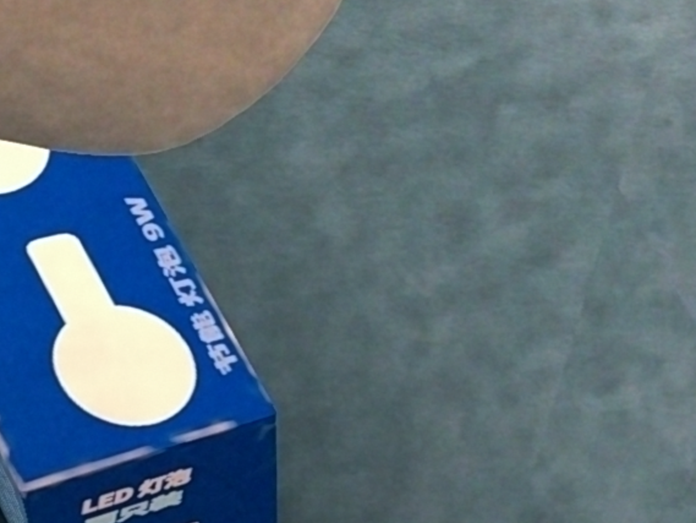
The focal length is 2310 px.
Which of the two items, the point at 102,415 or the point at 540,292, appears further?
the point at 540,292

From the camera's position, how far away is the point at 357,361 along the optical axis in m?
0.534

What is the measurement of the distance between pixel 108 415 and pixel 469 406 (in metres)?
0.111

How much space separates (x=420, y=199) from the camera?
1.915 feet

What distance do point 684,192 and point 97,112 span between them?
0.270 metres

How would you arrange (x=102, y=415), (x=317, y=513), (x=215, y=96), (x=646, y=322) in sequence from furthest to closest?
(x=646, y=322), (x=317, y=513), (x=102, y=415), (x=215, y=96)

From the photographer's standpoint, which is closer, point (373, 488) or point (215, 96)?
point (215, 96)

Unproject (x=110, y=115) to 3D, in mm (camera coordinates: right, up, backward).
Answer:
(-37, 22, -357)

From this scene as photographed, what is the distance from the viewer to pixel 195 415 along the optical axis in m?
0.444

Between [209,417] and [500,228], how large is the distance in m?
0.153

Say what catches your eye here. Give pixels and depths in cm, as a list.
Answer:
- blue light bulb box (71, 256): 47.8 cm

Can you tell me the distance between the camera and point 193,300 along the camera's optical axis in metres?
0.470

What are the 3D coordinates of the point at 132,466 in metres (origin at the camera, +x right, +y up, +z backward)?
(-0.041, -0.038, -0.437)

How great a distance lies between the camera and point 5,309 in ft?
1.521

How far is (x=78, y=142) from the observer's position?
366 millimetres

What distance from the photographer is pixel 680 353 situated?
0.545 metres

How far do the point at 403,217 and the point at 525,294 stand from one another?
40 mm

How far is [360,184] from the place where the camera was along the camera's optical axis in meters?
0.586
